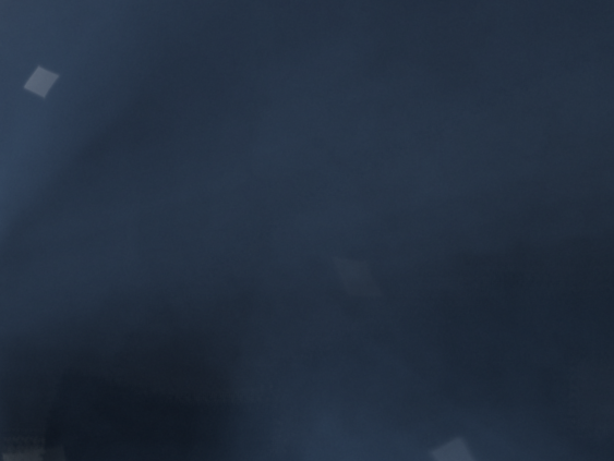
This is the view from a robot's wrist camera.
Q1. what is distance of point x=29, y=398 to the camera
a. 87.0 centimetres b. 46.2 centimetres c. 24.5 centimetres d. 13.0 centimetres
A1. d

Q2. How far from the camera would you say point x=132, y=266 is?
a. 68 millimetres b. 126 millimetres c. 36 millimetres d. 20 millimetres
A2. b

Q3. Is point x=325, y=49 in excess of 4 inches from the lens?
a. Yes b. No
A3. a

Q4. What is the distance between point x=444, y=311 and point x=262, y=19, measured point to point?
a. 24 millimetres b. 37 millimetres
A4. b

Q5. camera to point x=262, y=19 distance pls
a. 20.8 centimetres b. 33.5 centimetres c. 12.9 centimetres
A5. c

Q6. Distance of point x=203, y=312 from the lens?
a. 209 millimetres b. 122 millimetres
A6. b

